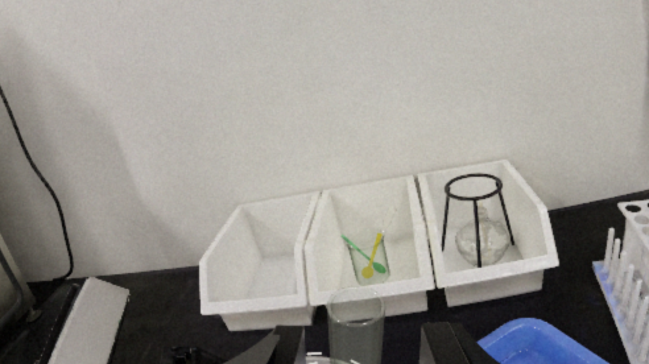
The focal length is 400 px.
Looking down the gripper's axis, how far ahead of the tips is the spot at pixel (273,306)? Answer: 34.4 centimeters
To get my fingers lined up with the spot at pixel (582,325), which way and how far do I move sideways? Answer: 27.8 centimeters right
Left/right offset of the spot at pixel (273,306) with respect to the end effector? Answer: 10.9 centimeters left
How far in front of the tool tip does the spot at pixel (582,325) sit along the approach axis, ignoring sideways offset? Answer: 26.5 centimeters
